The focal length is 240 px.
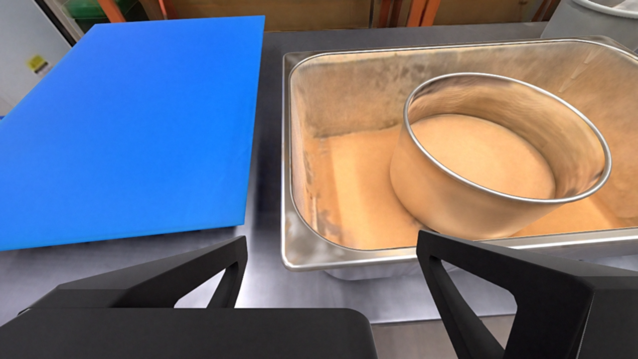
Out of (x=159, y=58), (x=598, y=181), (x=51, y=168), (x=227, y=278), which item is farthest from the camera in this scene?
(x=159, y=58)

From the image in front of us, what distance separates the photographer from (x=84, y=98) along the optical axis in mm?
436

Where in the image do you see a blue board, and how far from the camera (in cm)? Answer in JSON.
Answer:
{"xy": [122, 137], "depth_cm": 37.2}

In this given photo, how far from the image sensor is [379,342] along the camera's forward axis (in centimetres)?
98.0

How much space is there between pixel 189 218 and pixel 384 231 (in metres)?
0.264

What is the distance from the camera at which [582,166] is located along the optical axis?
304 millimetres

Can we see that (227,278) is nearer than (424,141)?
Yes

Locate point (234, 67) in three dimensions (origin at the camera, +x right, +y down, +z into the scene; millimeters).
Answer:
(-167, -221, 482)

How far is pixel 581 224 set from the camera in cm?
36.6

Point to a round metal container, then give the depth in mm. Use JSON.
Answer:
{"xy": [491, 167], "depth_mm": 355}

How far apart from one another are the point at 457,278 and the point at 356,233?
14.5cm

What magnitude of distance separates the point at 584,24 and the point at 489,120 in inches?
17.84

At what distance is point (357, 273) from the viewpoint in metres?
0.271

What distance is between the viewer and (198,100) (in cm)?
42.1

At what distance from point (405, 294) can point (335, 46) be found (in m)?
0.660

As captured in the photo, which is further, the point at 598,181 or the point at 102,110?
the point at 102,110

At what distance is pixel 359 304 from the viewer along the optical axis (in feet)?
1.014

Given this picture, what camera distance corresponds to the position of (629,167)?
362 mm

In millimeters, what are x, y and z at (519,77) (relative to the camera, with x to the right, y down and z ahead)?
(349, -179, 427)
